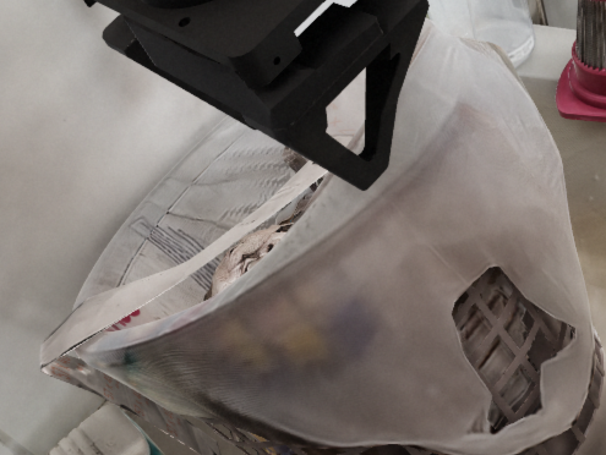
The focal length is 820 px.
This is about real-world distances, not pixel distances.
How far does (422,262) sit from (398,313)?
0.03m

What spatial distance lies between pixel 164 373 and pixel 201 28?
0.20 meters

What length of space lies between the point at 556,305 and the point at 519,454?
0.08 metres

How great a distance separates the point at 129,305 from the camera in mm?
411

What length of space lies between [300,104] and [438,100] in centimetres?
16.6

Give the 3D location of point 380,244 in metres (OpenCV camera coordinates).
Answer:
(0.033, 0.007, 0.359)

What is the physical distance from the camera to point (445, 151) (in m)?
0.39

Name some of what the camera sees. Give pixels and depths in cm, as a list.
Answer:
- long pale paper strip (87,312): 44.0 cm

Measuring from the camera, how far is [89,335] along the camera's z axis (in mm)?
416

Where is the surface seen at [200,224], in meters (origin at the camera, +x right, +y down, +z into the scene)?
(-0.071, -0.002, 0.564)

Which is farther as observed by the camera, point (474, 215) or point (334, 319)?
point (474, 215)

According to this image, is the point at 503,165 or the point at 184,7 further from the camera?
the point at 503,165

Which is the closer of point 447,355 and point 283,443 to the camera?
point 447,355

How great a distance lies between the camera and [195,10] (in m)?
0.24

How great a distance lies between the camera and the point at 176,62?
0.863 ft

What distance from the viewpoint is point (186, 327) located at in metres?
0.35

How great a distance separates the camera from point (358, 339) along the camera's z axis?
0.37 metres

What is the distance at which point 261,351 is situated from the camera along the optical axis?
363 millimetres
